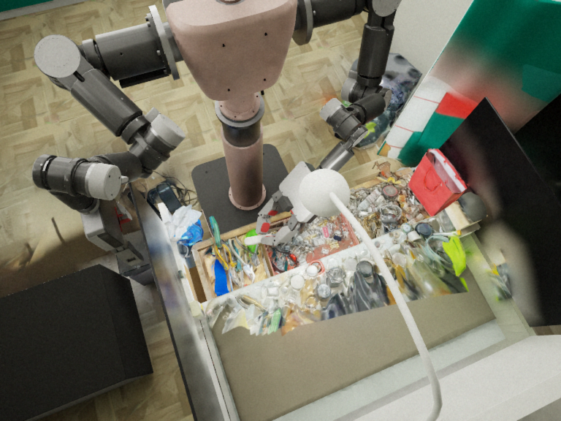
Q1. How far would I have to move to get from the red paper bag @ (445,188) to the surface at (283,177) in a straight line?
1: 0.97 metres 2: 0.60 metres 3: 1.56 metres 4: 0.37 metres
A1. 1

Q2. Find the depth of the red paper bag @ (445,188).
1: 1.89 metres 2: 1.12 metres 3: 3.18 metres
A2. 2

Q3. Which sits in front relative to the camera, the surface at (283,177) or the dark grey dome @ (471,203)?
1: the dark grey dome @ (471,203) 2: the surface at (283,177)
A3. 1

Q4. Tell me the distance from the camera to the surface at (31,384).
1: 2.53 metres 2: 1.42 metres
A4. 2

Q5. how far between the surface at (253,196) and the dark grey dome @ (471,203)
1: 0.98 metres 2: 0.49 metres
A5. 1

